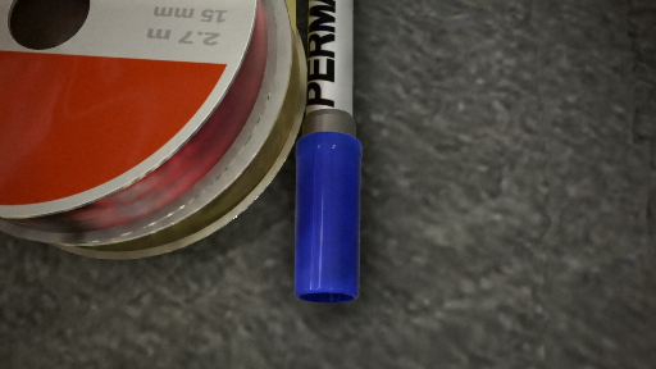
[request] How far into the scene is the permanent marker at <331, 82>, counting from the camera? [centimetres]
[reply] 17.7 centimetres
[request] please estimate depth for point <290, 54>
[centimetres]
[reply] 17.4 centimetres
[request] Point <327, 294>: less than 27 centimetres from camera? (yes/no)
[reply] Yes
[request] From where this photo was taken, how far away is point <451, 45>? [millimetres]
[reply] 193 millimetres
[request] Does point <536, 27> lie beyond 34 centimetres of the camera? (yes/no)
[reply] No
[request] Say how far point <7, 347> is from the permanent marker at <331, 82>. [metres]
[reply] 0.111 metres
